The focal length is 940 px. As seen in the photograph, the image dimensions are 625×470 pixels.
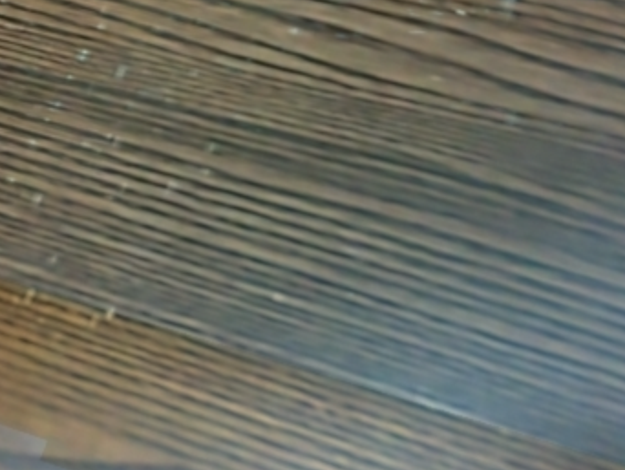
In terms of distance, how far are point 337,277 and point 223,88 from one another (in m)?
0.06

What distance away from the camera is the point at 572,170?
0.788ft

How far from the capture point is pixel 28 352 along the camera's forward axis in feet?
0.76

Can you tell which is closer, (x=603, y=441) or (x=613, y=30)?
(x=603, y=441)

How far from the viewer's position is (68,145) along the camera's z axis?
25.3cm

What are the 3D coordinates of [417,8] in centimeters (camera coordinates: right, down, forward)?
(2.8, -6.1, 26.1)

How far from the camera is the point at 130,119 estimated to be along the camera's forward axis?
0.26 metres

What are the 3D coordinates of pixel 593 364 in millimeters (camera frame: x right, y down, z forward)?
(65, 30, 222)

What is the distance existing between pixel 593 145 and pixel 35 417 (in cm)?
15.4

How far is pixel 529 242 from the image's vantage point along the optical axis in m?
0.23

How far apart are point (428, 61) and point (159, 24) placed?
7.5 cm

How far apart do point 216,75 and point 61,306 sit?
0.246 feet

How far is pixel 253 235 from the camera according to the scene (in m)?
0.24

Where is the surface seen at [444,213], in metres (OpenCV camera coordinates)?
(0.033, -0.005, 0.238)

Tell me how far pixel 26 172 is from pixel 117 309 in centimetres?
4.8

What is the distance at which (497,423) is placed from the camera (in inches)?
8.60

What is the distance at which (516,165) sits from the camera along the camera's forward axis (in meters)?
0.24

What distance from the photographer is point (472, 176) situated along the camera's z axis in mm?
241

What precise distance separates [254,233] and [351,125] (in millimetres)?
39
